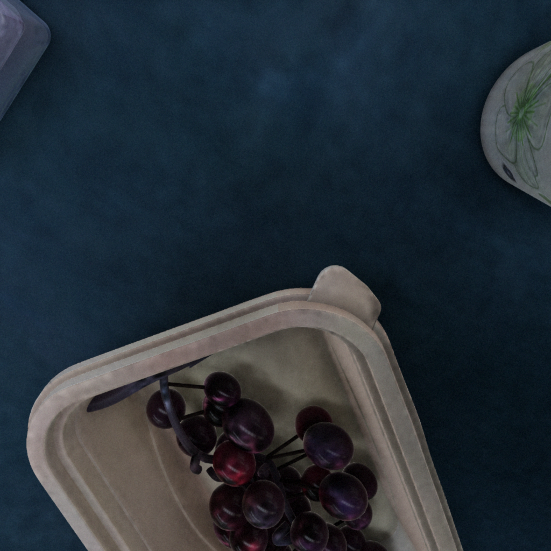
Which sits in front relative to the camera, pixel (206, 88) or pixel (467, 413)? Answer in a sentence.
Out of pixel (206, 88) and pixel (467, 413), closest to the camera is pixel (206, 88).

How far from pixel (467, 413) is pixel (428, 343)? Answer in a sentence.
The direct distance between pixel (428, 343) and pixel (467, 413) works out to 4.2 centimetres.

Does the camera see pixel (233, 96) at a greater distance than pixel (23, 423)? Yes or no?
no

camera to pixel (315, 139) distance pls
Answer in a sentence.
Pixel (315, 139) lies at roughly 17.5 centimetres from the camera.

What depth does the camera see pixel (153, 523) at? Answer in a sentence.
Pixel (153, 523) appears at a camera distance of 18.8 centimetres.

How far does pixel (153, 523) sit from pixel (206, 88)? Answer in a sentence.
The estimated distance from pixel (153, 523) to pixel (206, 88) is 17.0 centimetres.

